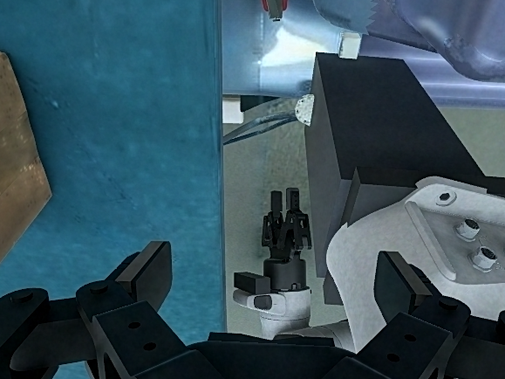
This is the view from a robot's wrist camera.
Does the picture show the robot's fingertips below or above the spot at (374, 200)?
below
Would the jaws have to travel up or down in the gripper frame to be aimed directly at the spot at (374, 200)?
down
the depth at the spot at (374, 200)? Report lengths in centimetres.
30.0
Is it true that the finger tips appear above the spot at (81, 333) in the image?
yes
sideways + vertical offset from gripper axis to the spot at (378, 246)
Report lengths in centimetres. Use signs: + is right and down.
[8.3, 4.7]
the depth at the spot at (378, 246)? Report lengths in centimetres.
29.1
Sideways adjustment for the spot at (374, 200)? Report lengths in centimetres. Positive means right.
8.2
